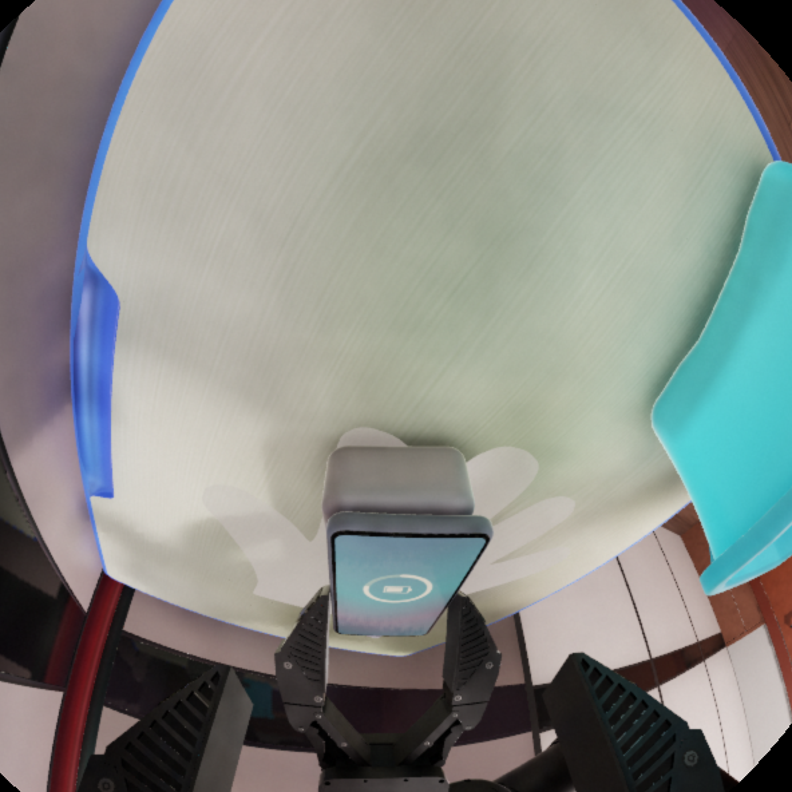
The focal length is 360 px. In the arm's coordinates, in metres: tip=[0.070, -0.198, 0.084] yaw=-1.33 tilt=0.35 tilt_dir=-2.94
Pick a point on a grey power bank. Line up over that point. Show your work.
Grey power bank: at (399, 476)
Spot straight below the gripper: (394, 441)
Error right in the image ≈ 0.002 m
Error up in the image ≈ 0.000 m
Image right, in the arm's axes = (cos(yaw), sin(yaw)) = (cos(-1.33), sin(-1.33)) = (0.238, -0.971)
Image up, in the arm's axes = (-sin(yaw), cos(yaw)) = (0.971, 0.238)
Move = error right · image right + error up · image up = 0.002 · (0.238, -0.971) + 0.000 · (0.971, 0.238) = (0.000, -0.002) m
Goal = tip + move = (0.070, -0.198) + (0.000, -0.002) = (0.070, -0.200) m
Distance to move = √(0.000² + (-0.002)²) = 0.002 m
Lined up before the move (within 0.02 m)? 0.002 < 0.02, so yes
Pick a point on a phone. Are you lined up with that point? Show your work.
Phone: at (393, 578)
Spot straight below the gripper: (394, 441)
Error right in the image ≈ 0.001 m
Error up in the image ≈ -0.051 m
Image right, in the arm's axes = (cos(yaw), sin(yaw)) = (cos(-1.33), sin(-1.33)) = (0.238, -0.971)
Image up, in the arm's axes = (-sin(yaw), cos(yaw)) = (0.971, 0.238)
Move = error right · image right + error up · image up = 0.001 · (0.238, -0.971) + (-0.051) · (0.971, 0.238) = (-0.049, -0.013) m
Goal = tip + move = (0.070, -0.198) + (-0.049, -0.013) = (0.021, -0.211) m
Distance to move = √((-0.049)² + (-0.013)²) = 0.051 m
Lined up (within 0.02 m)? 0.051 ≥ 0.02, so no
